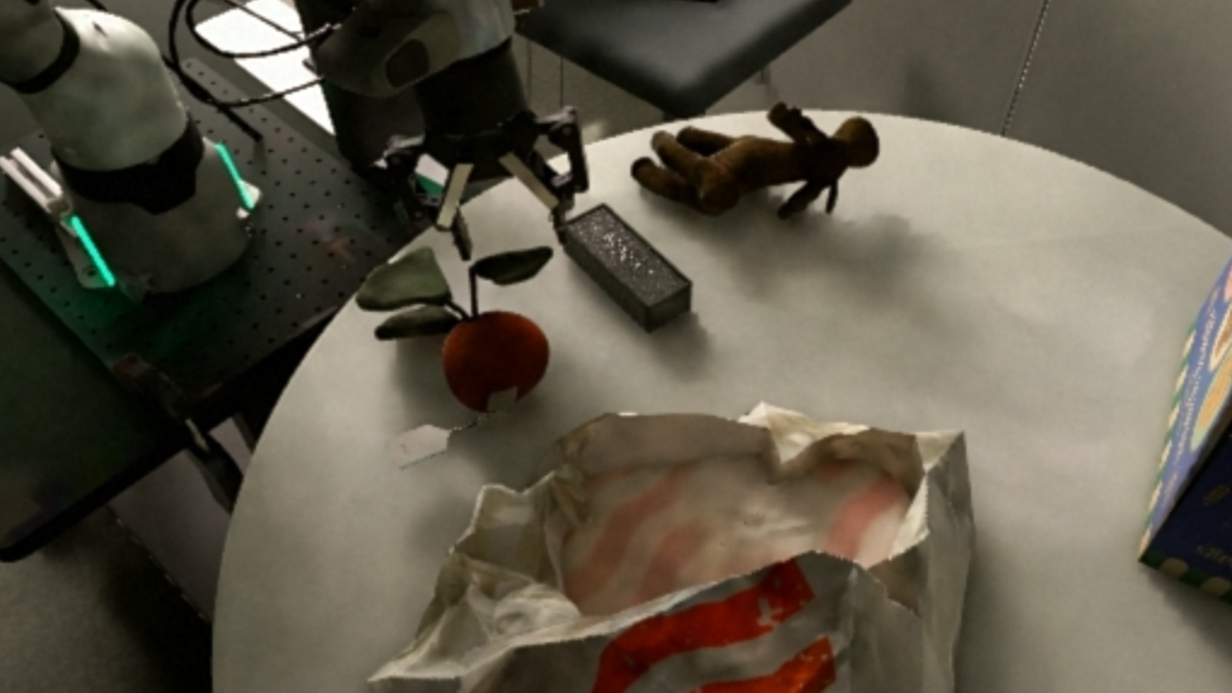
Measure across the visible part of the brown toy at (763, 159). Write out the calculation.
Real size: about 19.6 cm
Edges: (657, 156), (874, 163)
Size in pixels = sqrt((874 - 657)^2 + (163 - 156)^2) = 217 px
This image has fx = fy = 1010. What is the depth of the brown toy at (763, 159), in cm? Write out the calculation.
Distance = focal length * real size / size in pixels = 1010 * 19.6 / 217 = 91.2 cm
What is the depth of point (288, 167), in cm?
107.1
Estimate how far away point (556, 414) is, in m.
0.775
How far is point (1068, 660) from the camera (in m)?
0.655
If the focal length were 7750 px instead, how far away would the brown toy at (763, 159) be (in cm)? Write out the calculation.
Distance = focal length * real size / size in pixels = 7750 * 19.6 / 217 = 700.0 cm
